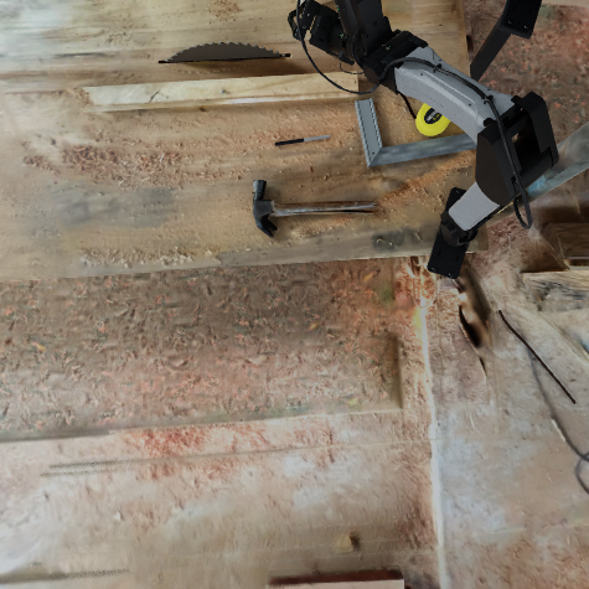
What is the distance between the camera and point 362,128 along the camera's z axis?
37.92 inches

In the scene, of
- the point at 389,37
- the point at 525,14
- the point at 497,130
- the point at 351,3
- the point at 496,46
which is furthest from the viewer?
the point at 496,46

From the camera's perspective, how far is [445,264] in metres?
0.944

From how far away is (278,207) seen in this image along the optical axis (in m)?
0.974

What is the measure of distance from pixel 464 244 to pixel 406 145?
0.264 meters

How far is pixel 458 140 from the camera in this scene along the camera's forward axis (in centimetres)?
96.7

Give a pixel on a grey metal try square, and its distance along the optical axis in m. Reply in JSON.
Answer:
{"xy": [406, 150], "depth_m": 0.969}

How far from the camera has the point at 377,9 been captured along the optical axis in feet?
1.980

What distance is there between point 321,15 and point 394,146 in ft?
1.170

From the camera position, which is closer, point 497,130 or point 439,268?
point 497,130

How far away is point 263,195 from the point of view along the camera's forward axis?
978 millimetres

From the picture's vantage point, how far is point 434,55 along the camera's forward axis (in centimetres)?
58.6

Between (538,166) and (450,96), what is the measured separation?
0.151 metres

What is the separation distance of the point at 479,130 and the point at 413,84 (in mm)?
132

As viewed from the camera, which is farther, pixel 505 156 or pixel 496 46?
pixel 496 46

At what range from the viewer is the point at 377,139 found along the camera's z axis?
96.5 cm

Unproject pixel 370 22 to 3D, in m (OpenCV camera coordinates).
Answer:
(0.113, -0.416, 0.613)

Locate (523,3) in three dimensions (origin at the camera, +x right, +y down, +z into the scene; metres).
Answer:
(0.545, -0.702, 0.938)
